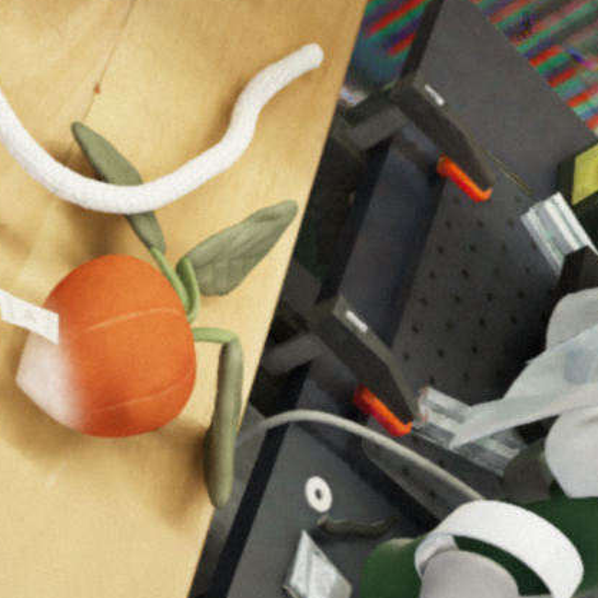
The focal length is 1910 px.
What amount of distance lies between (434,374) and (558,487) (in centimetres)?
18.5

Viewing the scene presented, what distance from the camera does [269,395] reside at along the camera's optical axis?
120.2 centimetres

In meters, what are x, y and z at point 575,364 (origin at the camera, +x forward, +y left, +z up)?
(1.154, -0.167, -0.039)

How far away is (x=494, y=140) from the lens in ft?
4.660

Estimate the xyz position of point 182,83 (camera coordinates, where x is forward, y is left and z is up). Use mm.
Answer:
(1032, 63, 116)

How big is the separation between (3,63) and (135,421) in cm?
20.7

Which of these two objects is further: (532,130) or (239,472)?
(239,472)

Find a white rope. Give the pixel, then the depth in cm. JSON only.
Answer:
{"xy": [212, 165], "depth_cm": 95.6}

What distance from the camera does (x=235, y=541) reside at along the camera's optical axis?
109.4 centimetres

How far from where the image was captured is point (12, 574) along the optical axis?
2.721 ft

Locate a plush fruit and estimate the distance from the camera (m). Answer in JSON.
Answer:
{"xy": [97, 365], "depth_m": 0.828}

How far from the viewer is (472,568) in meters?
1.046

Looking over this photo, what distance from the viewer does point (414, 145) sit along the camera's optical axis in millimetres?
1345

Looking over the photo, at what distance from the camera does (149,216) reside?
92.4 centimetres

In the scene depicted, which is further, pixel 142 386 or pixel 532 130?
pixel 532 130

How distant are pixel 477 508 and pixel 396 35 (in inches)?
55.09

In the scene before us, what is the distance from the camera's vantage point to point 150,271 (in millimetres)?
857

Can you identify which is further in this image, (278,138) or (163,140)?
(278,138)

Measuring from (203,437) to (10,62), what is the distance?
0.209 m
